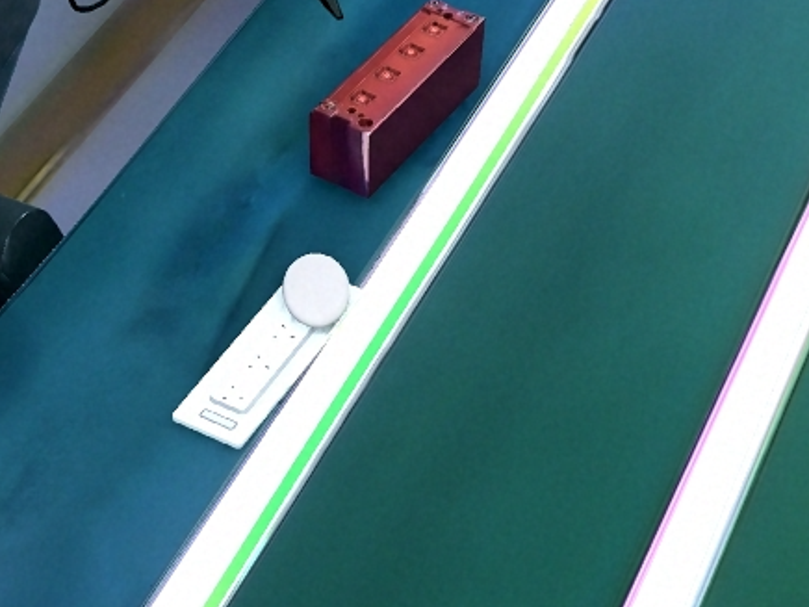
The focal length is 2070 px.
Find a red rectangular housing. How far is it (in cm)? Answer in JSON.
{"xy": [385, 101], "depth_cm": 159.6}
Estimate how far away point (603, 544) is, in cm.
138.1
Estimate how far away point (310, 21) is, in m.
1.78
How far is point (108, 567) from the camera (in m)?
1.36
